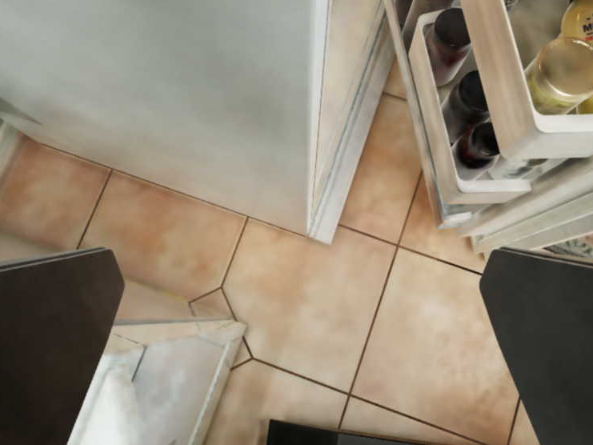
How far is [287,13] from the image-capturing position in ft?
0.946

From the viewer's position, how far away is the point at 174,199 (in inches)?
45.30

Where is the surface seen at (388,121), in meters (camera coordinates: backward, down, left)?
(-1.187, -0.246, -0.223)

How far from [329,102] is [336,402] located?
0.661 m

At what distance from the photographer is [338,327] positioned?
109.4 centimetres

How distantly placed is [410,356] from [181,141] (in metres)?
0.710

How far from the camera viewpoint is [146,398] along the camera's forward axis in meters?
0.429

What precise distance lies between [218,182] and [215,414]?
1.720 feet

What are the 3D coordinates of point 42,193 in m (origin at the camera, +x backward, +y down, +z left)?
(-1.154, -0.069, 0.598)

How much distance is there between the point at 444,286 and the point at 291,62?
2.874ft

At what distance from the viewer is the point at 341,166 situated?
1121 mm

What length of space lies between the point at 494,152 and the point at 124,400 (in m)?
0.554

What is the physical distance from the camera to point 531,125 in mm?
461

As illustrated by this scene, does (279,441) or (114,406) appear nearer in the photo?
(114,406)

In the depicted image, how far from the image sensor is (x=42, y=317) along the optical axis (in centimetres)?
7.1

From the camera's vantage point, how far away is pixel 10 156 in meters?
1.172

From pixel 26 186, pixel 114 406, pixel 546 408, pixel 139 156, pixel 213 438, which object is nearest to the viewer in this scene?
pixel 546 408

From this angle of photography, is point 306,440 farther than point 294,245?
No

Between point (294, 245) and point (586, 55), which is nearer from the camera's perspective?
point (586, 55)

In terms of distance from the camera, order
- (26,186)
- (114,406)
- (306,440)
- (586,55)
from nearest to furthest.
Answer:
(114,406) < (586,55) < (306,440) < (26,186)

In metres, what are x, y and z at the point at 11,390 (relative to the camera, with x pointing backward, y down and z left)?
(-0.064, 0.022, 0.037)

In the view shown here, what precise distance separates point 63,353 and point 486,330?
1136 millimetres

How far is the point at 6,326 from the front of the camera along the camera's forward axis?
0.063 metres
